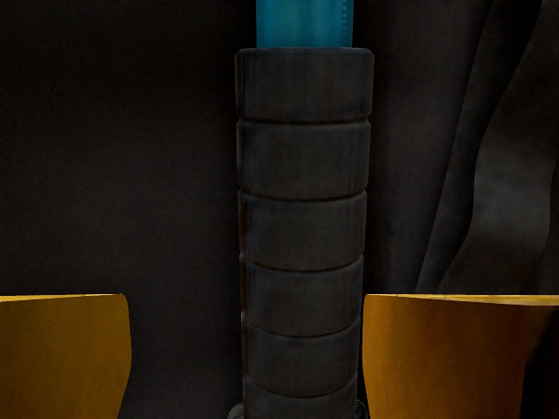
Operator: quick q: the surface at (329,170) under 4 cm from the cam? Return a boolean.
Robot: False
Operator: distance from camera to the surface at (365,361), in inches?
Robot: 3.4 in.
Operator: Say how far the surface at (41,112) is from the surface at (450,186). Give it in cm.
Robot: Estimated: 8.9 cm.
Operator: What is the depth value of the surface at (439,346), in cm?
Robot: Estimated at 4.2 cm.
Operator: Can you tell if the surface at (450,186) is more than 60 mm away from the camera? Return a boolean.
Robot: True
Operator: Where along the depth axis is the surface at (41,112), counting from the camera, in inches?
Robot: It's roughly 3.8 in from the lens.
